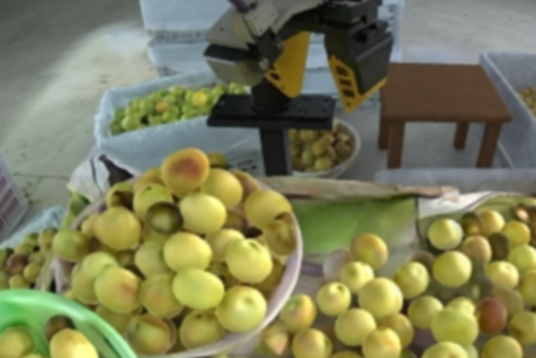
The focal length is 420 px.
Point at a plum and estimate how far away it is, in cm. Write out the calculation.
Position in the image: (198, 211)
Endpoints: (178, 205), (224, 221)
Apparent span = sqrt((224 - 178)^2 + (221 - 205)^2) = 49 px
True span ≈ 4.2 cm
Depth = focal length * true span / apparent span = 420 * 4.2 / 49 = 36.0 cm
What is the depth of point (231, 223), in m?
0.390
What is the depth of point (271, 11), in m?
0.239
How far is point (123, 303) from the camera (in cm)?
29.3
